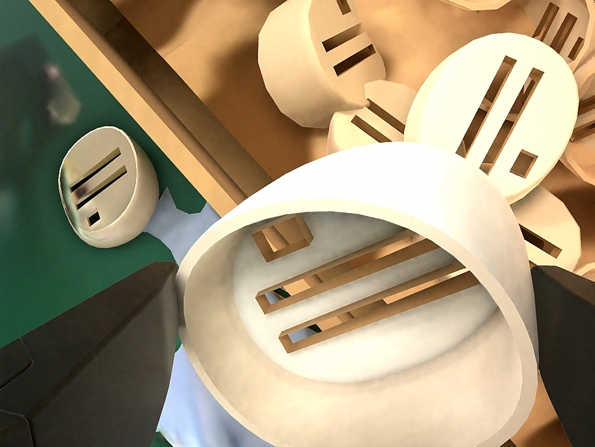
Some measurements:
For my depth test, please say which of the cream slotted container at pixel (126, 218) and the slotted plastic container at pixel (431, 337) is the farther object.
cream slotted container

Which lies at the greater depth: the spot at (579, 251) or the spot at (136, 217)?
spot at (136, 217)

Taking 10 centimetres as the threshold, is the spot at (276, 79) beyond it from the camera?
Yes

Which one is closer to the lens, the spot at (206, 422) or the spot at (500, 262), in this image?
spot at (500, 262)

